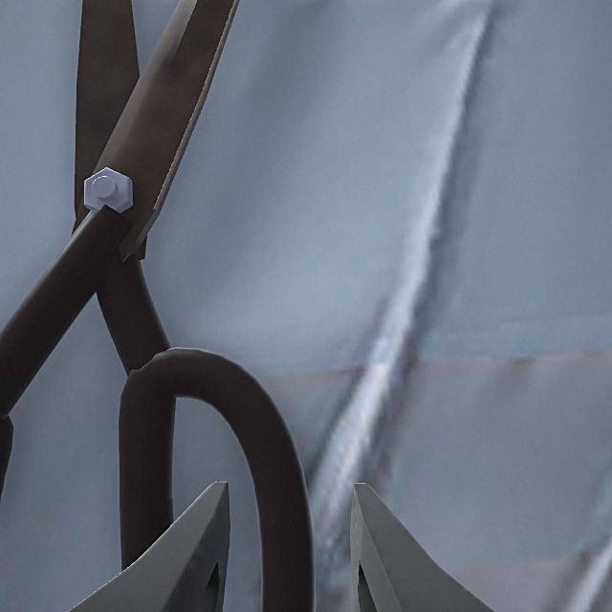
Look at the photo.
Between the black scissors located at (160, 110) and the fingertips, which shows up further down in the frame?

The fingertips

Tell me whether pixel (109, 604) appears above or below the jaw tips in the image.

Below

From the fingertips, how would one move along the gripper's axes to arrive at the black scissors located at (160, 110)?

Left by 0.035 m, then up by 0.072 m, then forward by 0.067 m

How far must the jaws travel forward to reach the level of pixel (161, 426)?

0.021 m

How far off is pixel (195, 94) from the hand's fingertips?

0.107 m

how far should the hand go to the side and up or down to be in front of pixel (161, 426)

Left by 0.031 m, then up by 0.005 m

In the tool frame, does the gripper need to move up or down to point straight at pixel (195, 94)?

Up

